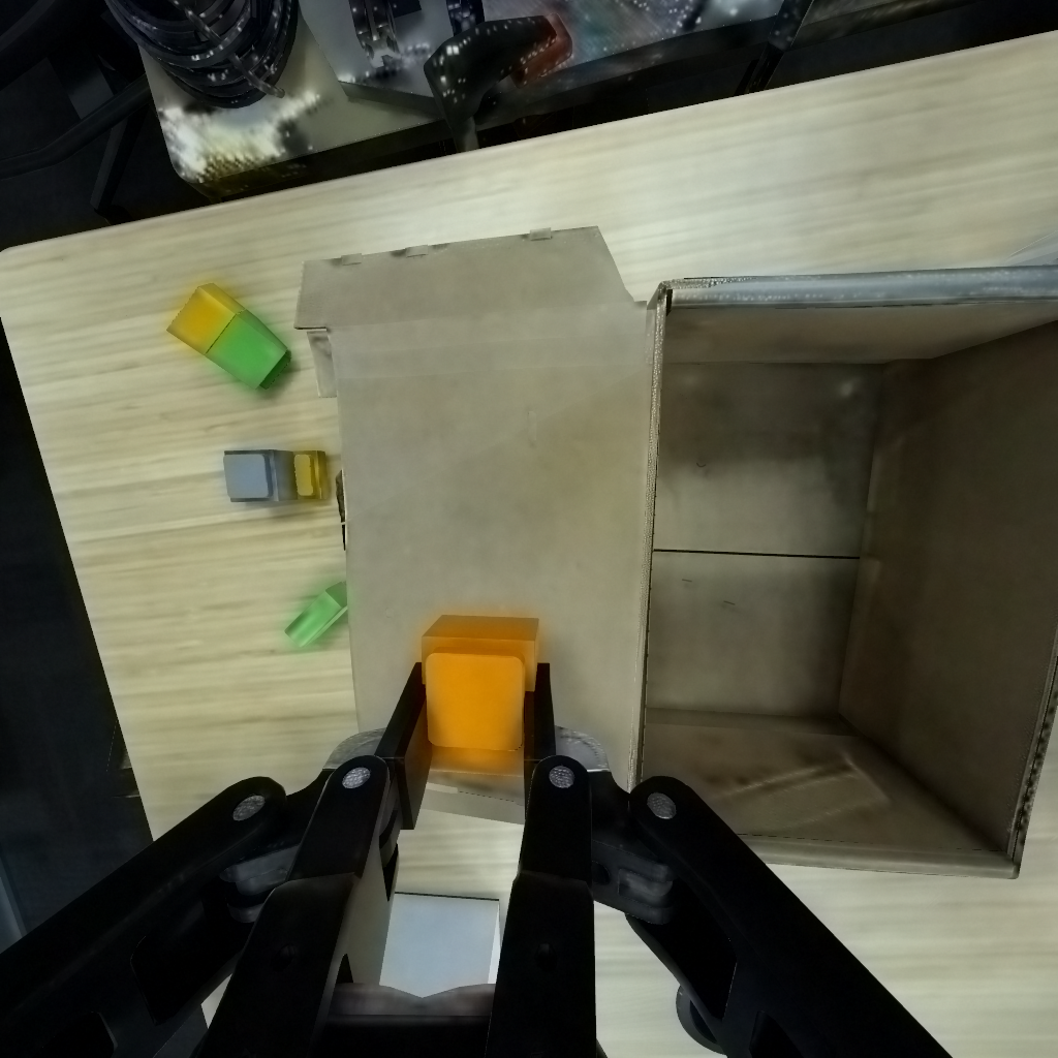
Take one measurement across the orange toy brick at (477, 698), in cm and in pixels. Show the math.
Physical span: about 4.5 cm
Edges: (474, 773), (481, 615)
Span in the image = sqrt((481 - 474)^2 + (773 - 615)^2) = 158 px
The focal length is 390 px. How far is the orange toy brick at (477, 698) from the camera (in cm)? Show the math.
Distance = focal length * physical span / span in the image = 390 * 4.5 / 158 = 11.1 cm
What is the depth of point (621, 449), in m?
0.150
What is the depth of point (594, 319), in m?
0.145
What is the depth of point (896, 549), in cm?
22.0
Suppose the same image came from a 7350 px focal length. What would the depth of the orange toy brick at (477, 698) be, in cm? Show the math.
Distance = focal length * physical span / span in the image = 7350 * 4.5 / 158 = 209.3 cm
